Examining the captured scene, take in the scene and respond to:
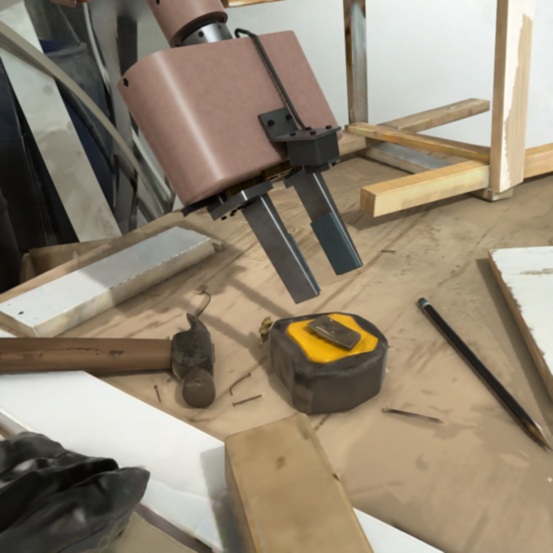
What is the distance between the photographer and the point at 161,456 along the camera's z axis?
0.341m

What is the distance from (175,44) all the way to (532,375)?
347mm

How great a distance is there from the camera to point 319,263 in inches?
23.26

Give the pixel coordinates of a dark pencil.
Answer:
(481, 366)

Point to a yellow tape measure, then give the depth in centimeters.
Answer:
[345,364], 38.3 centimeters

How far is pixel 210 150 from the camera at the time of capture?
330 millimetres

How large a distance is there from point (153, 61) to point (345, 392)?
0.240 m

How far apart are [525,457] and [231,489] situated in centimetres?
18.8

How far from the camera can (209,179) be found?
33.0 centimetres

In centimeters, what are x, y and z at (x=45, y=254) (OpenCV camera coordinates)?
(-65.3, -6.2, 161.7)

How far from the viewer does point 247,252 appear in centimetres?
61.9

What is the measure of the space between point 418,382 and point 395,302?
11.2cm

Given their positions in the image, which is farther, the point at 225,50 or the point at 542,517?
the point at 225,50

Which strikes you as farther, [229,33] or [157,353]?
[157,353]

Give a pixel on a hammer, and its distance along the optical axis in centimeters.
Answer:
[189,345], 42.9 centimeters

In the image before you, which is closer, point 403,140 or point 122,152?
point 403,140

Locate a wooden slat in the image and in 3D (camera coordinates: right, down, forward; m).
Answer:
(470, 150), at (0.241, -0.157, 0.713)

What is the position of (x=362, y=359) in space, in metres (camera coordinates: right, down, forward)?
(0.058, 0.057, 0.387)

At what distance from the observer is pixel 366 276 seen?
56.3cm

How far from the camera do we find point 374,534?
289 mm

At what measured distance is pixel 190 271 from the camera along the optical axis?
1.926 ft
